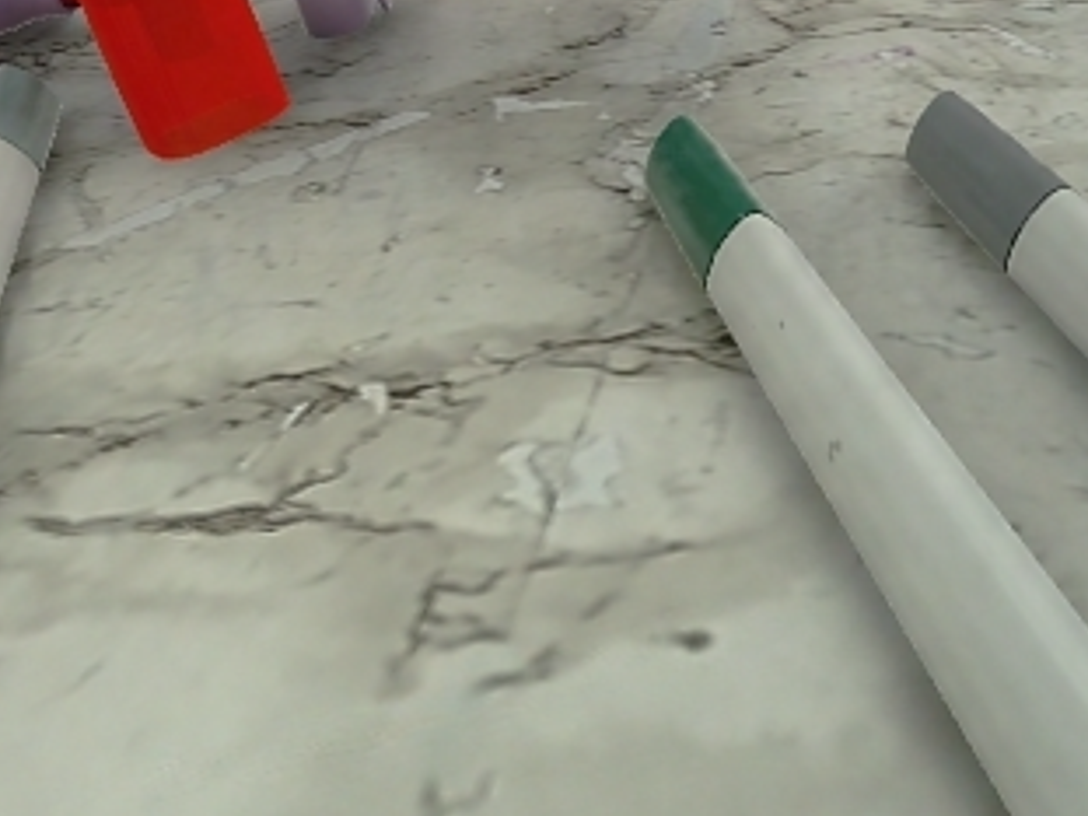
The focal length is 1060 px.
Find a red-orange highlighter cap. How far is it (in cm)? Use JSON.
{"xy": [201, 89], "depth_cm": 18.4}
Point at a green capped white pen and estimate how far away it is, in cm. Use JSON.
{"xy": [1061, 709], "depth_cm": 7.6}
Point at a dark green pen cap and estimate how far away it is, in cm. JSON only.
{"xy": [701, 201], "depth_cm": 13.8}
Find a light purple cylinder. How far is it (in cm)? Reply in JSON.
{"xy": [327, 8], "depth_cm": 22.1}
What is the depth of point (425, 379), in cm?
13.2
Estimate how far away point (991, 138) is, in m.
0.138
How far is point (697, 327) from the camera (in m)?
0.134
